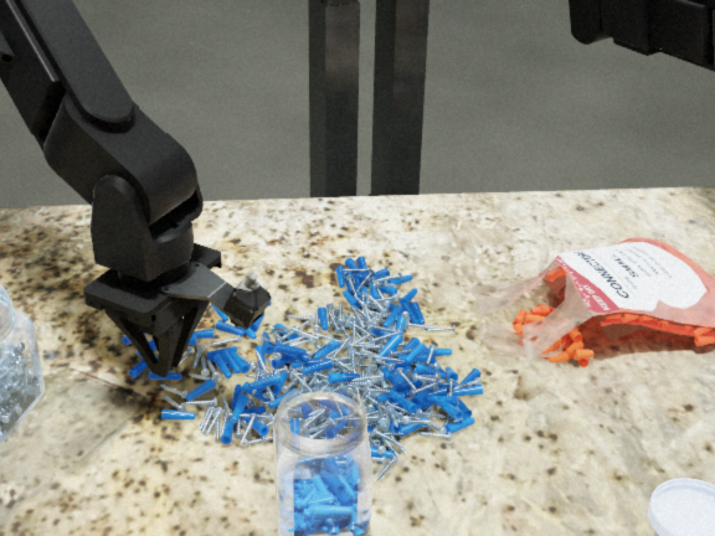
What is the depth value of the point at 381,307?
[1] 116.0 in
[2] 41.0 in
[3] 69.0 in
[2]
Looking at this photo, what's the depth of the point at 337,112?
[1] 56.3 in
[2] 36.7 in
[1]
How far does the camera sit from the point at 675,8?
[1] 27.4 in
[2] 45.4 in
[2]
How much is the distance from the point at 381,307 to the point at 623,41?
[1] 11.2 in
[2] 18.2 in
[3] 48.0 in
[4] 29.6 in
[2]
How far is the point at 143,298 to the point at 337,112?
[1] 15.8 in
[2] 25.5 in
[2]
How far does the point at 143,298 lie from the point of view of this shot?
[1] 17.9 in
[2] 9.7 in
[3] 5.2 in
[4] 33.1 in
[4]
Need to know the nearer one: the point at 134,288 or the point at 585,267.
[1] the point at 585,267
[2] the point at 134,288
[2]
